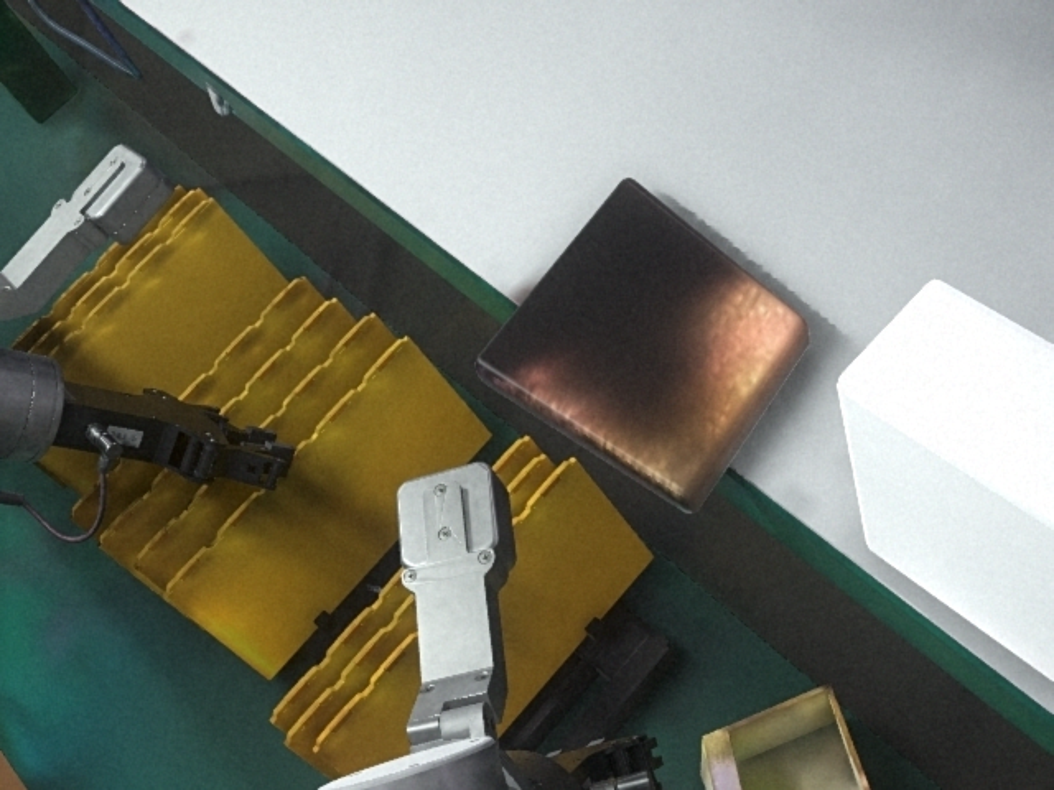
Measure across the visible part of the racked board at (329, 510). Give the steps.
Physical size ≈ 21.7 cm
Opposite edges: (214, 636), (446, 382)
Size in the image = √((446 - 214)² + (636 - 382)²) = 344 px
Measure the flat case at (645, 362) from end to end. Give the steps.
Physical size ≈ 7.6 cm
Opposite edges: (579, 444), (731, 257)
Size in the image = √((731 - 579)² + (444 - 257)²) = 241 px
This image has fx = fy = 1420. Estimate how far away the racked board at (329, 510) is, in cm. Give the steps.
Distance from the camera = focal length × physical size / size in the image = 1420 × 21.7 / 344 = 89.6 cm
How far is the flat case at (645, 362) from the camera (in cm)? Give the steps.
Distance from the camera = focal length × physical size / size in the image = 1420 × 7.6 / 241 = 44.8 cm
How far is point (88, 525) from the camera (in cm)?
91.4
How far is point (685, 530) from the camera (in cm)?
91.2
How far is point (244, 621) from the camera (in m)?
0.89
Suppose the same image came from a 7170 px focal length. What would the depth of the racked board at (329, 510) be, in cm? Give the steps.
Distance from the camera = focal length × physical size / size in the image = 7170 × 21.7 / 344 = 452.3 cm
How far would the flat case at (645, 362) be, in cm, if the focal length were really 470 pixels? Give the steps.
Distance from the camera = focal length × physical size / size in the image = 470 × 7.6 / 241 = 14.8 cm
